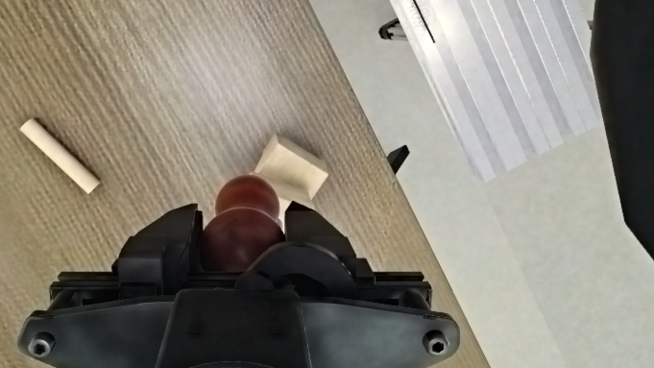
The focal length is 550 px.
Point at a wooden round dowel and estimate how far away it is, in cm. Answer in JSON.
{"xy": [64, 161], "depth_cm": 28.5}
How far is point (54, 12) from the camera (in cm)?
27.5
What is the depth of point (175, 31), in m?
0.277
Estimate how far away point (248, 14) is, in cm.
27.5
